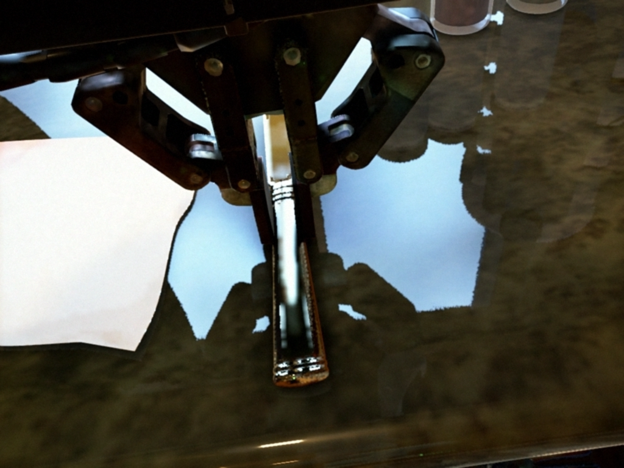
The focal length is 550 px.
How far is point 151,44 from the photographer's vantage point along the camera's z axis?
14.4cm

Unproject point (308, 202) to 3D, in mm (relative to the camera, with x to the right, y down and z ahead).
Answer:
(-1, -14, 241)

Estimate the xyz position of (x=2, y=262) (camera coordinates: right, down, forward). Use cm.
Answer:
(-15.2, 1.4, 27.2)

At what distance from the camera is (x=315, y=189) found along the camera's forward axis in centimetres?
23.9

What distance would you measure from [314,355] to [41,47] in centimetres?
15.1

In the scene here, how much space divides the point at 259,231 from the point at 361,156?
62 mm

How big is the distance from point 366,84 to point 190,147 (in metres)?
0.076

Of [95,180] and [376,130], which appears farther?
[95,180]

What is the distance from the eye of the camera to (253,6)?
82 mm

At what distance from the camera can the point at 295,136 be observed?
0.668ft

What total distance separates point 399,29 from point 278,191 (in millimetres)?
110

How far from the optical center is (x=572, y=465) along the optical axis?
28.1cm

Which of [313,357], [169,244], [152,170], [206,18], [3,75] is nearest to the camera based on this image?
[206,18]

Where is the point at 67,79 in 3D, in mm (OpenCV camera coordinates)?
(-64, -40, 144)

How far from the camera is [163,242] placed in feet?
0.881

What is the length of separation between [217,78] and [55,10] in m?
0.106

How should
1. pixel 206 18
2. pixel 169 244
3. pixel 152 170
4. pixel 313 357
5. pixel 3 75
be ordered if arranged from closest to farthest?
pixel 206 18
pixel 3 75
pixel 313 357
pixel 169 244
pixel 152 170

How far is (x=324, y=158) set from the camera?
0.227 metres

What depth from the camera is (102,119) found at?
19.4cm

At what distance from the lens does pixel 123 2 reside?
7.8 centimetres

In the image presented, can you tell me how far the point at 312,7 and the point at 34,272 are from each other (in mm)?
230

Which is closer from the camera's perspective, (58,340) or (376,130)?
(376,130)

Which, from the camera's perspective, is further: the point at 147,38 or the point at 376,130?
the point at 376,130
